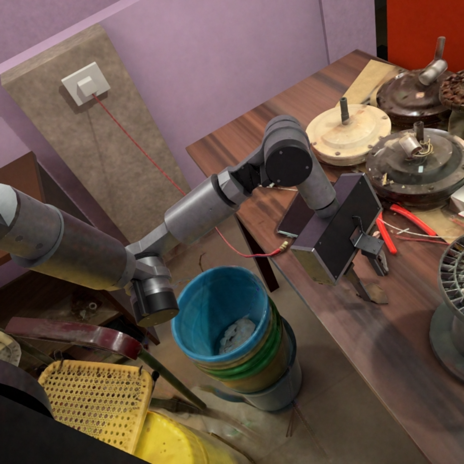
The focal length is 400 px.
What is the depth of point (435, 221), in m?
0.74
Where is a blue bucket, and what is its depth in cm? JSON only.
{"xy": [235, 298], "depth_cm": 117.8}
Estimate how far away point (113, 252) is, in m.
0.46
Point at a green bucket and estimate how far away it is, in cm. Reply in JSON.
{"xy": [258, 368], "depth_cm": 102.1}
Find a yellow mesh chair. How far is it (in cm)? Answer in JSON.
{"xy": [49, 333], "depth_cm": 99.3}
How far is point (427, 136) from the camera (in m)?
0.78
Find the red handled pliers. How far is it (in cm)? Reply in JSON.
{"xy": [384, 234], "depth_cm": 74.5}
